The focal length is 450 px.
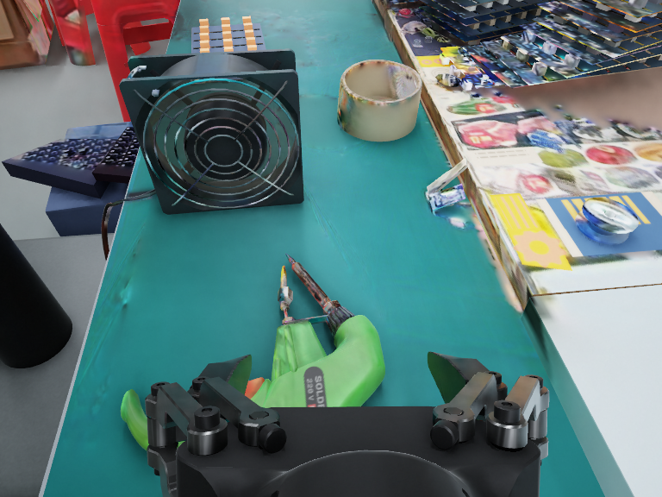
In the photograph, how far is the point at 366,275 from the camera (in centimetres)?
34.2

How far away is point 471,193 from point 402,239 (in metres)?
0.080

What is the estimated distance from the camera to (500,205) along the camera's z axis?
0.361m

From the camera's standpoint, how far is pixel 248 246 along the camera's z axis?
1.184 ft

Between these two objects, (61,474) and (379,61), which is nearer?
(61,474)

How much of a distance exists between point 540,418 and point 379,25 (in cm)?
63.6

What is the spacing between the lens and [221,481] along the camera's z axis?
0.334 ft

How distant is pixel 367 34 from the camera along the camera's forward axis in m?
0.635

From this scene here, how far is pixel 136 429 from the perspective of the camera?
24.3 cm

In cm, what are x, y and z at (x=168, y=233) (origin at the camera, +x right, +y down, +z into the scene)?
(-13.4, -1.2, 36.9)

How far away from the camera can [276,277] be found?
340mm

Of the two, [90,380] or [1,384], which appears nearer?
[90,380]

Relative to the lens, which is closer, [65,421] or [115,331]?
[65,421]

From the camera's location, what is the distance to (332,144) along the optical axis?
17.95 inches

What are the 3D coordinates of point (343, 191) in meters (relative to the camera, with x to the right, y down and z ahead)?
(0.011, -0.051, 0.407)

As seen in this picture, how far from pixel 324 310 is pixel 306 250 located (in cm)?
7.3

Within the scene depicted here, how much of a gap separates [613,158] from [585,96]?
0.112 metres
